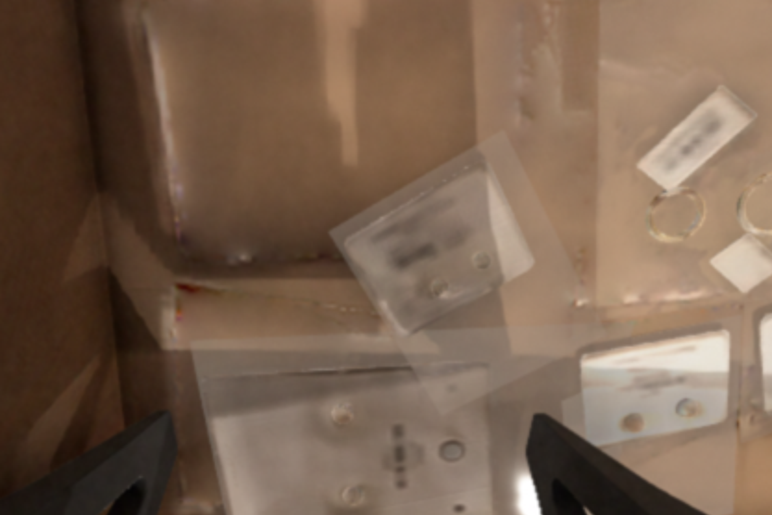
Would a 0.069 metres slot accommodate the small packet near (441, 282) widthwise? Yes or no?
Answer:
yes
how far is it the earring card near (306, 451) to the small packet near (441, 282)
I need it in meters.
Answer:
0.062
